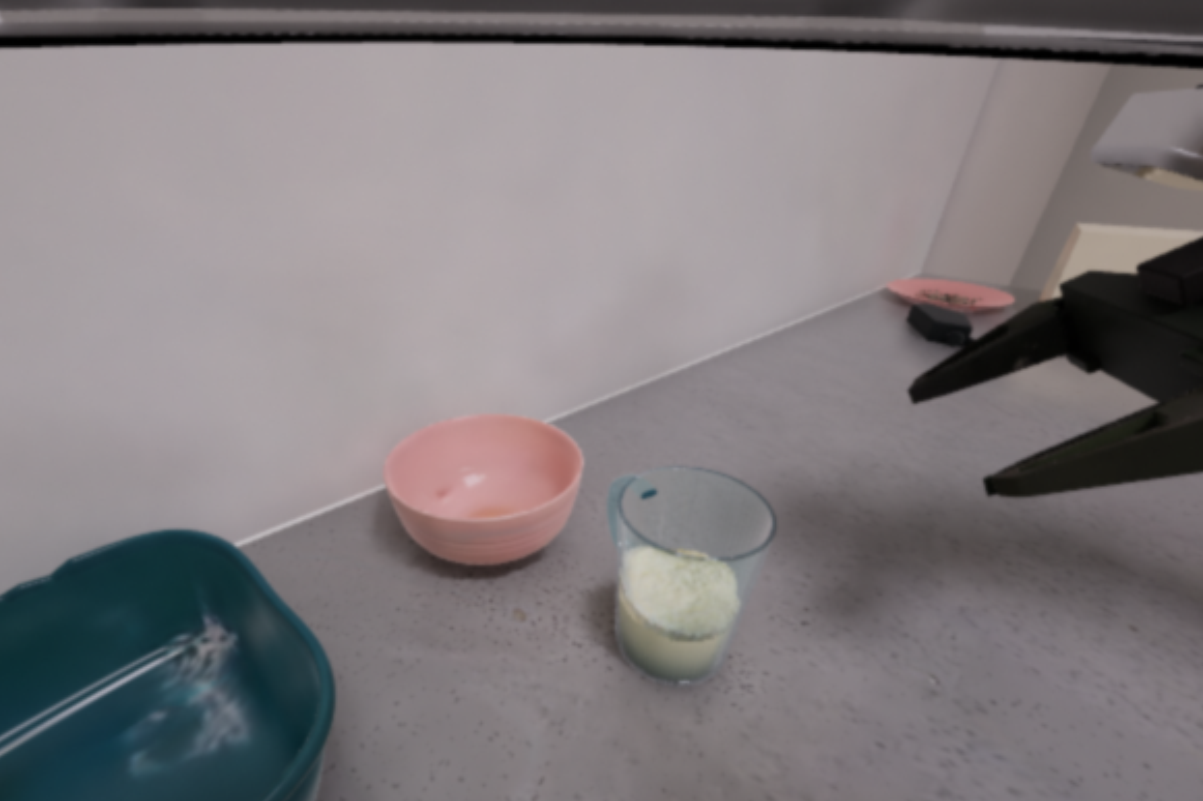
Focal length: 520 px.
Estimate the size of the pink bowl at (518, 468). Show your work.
True size ≈ 13.1 cm
Edge pixels: (387, 489), (577, 489)
Size in the image = 577 - 387 = 190 px
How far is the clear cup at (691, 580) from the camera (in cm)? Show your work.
True size ≈ 12.8 cm
Edge pixels: (691, 468), (691, 687)
Size in the image = 687 - 468 = 219 px
Depth = focal length * true size / size in the image = 520 * 12.8 / 219 = 30.4 cm
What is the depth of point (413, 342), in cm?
44.6
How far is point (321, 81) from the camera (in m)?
0.33
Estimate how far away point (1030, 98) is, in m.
1.23
